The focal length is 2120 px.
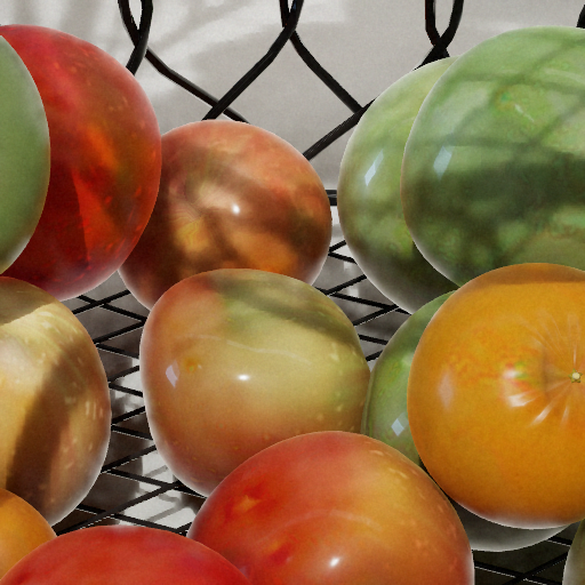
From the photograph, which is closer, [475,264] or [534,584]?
[475,264]

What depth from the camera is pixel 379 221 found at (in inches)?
21.64

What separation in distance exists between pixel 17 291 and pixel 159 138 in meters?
0.061

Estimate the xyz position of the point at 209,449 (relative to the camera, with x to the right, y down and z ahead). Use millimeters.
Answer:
(-19, 37, 495)

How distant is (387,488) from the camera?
0.446 meters

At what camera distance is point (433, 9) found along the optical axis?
0.598 meters

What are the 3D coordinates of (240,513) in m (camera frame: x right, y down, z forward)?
(-0.011, 0.047, 0.453)

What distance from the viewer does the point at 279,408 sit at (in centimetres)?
49.1

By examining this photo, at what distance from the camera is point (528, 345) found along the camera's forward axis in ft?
1.422

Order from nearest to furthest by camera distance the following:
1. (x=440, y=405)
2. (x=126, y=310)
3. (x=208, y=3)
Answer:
(x=440, y=405), (x=126, y=310), (x=208, y=3)

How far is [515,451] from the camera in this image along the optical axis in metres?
0.431

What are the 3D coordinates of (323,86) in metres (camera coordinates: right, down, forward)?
(0.010, -0.068, 0.699)

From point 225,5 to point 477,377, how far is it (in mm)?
329

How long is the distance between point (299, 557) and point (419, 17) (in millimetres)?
335

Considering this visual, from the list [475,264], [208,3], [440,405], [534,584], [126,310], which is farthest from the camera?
[208,3]

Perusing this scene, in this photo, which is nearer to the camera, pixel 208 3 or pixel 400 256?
pixel 400 256

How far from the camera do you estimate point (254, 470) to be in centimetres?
46.2

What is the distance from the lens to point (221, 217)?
0.542 m

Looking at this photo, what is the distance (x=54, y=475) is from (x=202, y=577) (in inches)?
3.25

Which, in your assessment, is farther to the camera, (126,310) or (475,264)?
(126,310)

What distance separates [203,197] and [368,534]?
5.30 inches

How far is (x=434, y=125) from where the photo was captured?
492mm

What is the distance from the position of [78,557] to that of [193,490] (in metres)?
0.114
